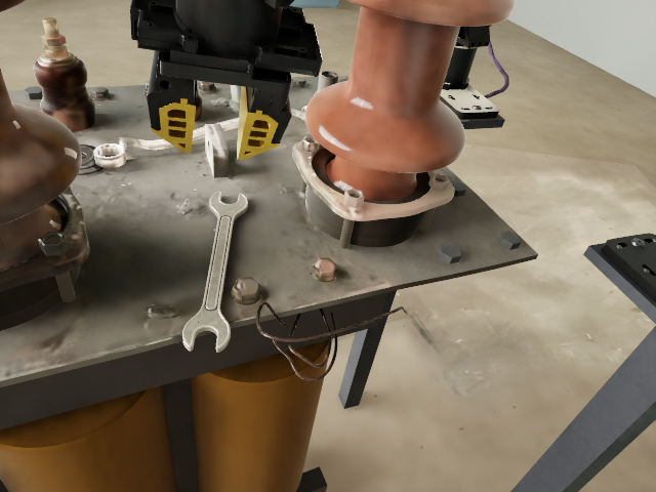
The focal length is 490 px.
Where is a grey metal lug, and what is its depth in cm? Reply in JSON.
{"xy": [218, 150], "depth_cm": 46.7}
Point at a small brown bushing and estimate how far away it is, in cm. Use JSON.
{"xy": [67, 104], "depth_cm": 49.3}
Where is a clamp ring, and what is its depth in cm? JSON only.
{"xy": [404, 212], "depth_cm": 40.3}
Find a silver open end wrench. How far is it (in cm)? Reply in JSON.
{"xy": [209, 309], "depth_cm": 35.1}
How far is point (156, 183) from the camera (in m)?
0.463
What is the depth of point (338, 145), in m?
0.369
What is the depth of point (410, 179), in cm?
42.4
